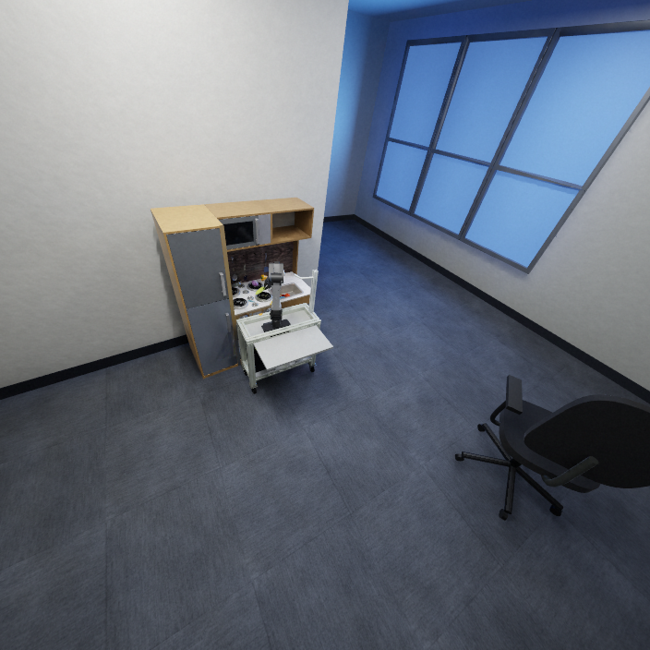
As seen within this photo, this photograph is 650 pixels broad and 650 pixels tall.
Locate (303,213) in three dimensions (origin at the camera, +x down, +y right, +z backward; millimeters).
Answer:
(-870, -174, -2102)

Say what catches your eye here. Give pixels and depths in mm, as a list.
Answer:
- freezer door [209,279]: 1695 mm
- fridge door [221,338]: 2034 mm

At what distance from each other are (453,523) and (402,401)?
0.846m

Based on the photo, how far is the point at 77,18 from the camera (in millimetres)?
1146

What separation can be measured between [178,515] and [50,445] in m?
0.987

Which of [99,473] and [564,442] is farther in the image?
[99,473]

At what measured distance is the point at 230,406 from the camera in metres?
2.019

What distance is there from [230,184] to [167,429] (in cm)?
176.1

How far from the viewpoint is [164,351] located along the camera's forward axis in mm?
2342

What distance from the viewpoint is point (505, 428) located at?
1617 mm

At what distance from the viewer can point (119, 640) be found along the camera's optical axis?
1124mm

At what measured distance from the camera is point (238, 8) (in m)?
1.411

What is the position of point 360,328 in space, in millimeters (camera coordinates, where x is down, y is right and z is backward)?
(29, 374, -2917)

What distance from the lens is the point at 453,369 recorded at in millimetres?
2614

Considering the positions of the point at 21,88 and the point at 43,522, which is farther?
the point at 43,522

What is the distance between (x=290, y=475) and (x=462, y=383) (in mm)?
1716

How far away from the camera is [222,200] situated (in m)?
1.911

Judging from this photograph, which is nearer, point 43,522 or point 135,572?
point 135,572
